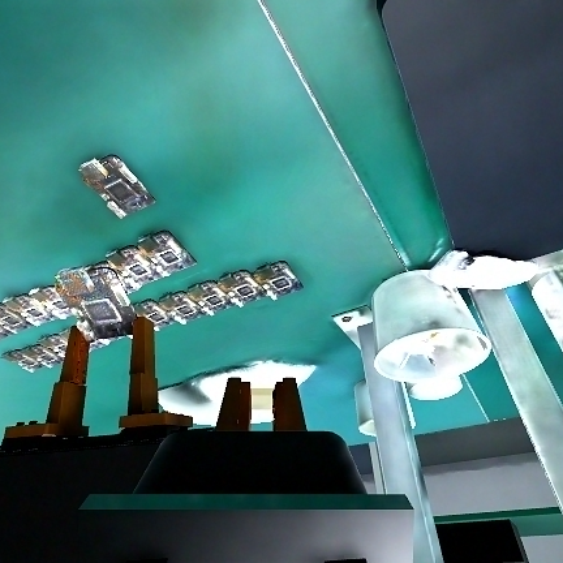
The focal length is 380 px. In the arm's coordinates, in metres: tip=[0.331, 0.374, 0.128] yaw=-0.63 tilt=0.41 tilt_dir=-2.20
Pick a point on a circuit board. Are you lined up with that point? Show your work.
Circuit board: pixel (99, 300)
Going straight down, the gripper lands at: (265, 90)
Error right in the image ~ -0.099 m
Error up in the image ~ -0.067 m
Image right, in the arm's axes = (cos(yaw), sin(yaw)) = (cos(-0.63), sin(-0.63)) = (0.808, -0.589)
Image up, in the arm's axes = (-sin(yaw), cos(yaw)) = (0.589, 0.808)
Move = error right * image right + error up * image up = -0.099 * (0.808, -0.589) + (-0.067) * (0.589, 0.808) = (-0.119, 0.004) m
New position = tip + move = (0.331, 0.374) + (-0.119, 0.004) = (0.212, 0.378) m
Length of the move = sqrt((-0.119)**2 + 0.004**2) = 0.119 m
Lined up (within 0.02 m)? 0.119 >= 0.02, so no
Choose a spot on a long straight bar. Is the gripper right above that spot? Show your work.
Long straight bar: pixel (518, 359)
Going straight down, the gripper lands at: (265, 90)
Error right in the image ~ 0.234 m
Error up in the image ~ -0.203 m
Image right, in the arm's axes = (cos(yaw), sin(yaw)) = (cos(-0.63), sin(-0.63)) = (0.808, -0.589)
Image up, in the arm's axes = (-sin(yaw), cos(yaw)) = (0.589, 0.808)
Move = error right * image right + error up * image up = 0.234 * (0.808, -0.589) + (-0.203) * (0.589, 0.808) = (0.070, -0.302) m
New position = tip + move = (0.331, 0.374) + (0.070, -0.302) = (0.401, 0.072) m
Length of the move = sqrt(0.070**2 + (-0.302)**2) = 0.310 m
Lined up (within 0.02 m)? 0.310 >= 0.02, so no
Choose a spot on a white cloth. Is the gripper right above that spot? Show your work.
White cloth: pixel (512, 273)
Going straight down, the gripper lands at: (265, 90)
Error right in the image ~ 0.221 m
Error up in the image ~ -0.144 m
Image right, in the arm's axes = (cos(yaw), sin(yaw)) = (cos(-0.63), sin(-0.63)) = (0.808, -0.589)
Image up, in the arm's axes = (-sin(yaw), cos(yaw)) = (0.589, 0.808)
Move = error right * image right + error up * image up = 0.221 * (0.808, -0.589) + (-0.144) * (0.589, 0.808) = (0.094, -0.247) m
New position = tip + move = (0.331, 0.374) + (0.094, -0.247) = (0.425, 0.127) m
Length of the move = sqrt(0.094**2 + (-0.247)**2) = 0.264 m
Lined up (within 0.02 m)? 0.264 >= 0.02, so no
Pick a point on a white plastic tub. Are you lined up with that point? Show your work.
White plastic tub: pixel (412, 292)
Going straight down, the gripper lands at: (265, 90)
Error right in the image ~ 0.144 m
Error up in the image ~ -0.180 m
Image right, in the arm's axes = (cos(yaw), sin(yaw)) = (cos(-0.63), sin(-0.63)) = (0.808, -0.589)
Image up, in the arm's axes = (-sin(yaw), cos(yaw)) = (0.589, 0.808)
Move = error right * image right + error up * image up = 0.144 * (0.808, -0.589) + (-0.180) * (0.589, 0.808) = (0.010, -0.230) m
New position = tip + move = (0.331, 0.374) + (0.010, -0.230) = (0.341, 0.144) m
Length of the move = sqrt(0.010**2 + (-0.230)**2) = 0.230 m
Lined up (within 0.02 m)? 0.230 >= 0.02, so no
